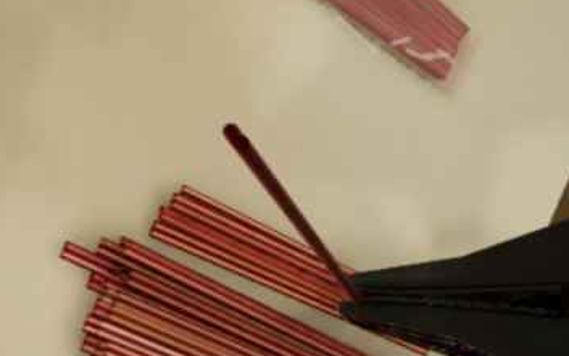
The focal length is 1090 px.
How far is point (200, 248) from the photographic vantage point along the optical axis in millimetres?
371

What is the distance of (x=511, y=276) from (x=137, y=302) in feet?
0.44

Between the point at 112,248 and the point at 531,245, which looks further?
the point at 112,248

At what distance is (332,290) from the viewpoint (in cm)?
40.0

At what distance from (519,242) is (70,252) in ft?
0.49

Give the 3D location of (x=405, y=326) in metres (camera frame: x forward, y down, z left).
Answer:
(0.276, 0.037, -0.030)

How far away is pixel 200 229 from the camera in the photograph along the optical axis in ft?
1.21

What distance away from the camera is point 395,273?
0.28m

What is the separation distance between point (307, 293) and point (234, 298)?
36 mm

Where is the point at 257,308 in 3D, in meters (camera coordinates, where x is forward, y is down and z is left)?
(0.374, 0.045, 0.009)

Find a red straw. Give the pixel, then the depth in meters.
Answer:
[350,289], 0.270 meters

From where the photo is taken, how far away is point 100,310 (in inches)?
13.65

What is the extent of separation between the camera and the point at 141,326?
1.154 ft

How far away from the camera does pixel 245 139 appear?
18.0cm

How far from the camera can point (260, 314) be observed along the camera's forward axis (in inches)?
14.74

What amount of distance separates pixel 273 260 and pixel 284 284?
0.01 metres
